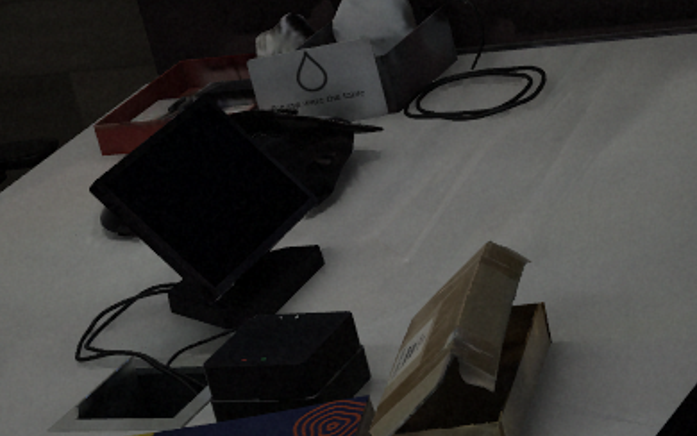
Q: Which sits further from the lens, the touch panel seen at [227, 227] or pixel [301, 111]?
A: Pixel [301, 111]
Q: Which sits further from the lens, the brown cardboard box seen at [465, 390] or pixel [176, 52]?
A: Pixel [176, 52]
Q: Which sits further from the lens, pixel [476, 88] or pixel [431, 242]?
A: Pixel [476, 88]
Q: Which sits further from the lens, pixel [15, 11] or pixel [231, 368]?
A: Pixel [15, 11]
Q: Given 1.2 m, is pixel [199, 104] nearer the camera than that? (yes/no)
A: No
